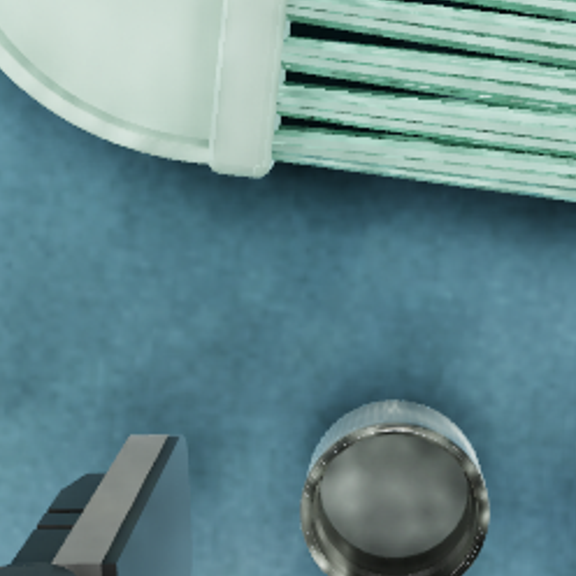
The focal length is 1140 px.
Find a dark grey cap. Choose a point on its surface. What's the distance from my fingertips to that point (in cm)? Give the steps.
Where the fingertips would meet: pixel (382, 511), depth ≈ 14.8 cm
Dark grey cap: pixel (358, 509), depth ≈ 16.6 cm
Ahead = object depth − fingertip depth = 16.6 − 14.8 = 1.8 cm
Right of the fingertips ≈ -0.3 cm
Down from the fingertips ≈ 0.5 cm
Straight-line distance = √(ahead² + right² + down²) = √(1.8² + (-0.3)² + 0.5²) = 1.9 cm
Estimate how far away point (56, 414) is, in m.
0.17
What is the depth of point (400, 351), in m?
0.17
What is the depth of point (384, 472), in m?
0.17
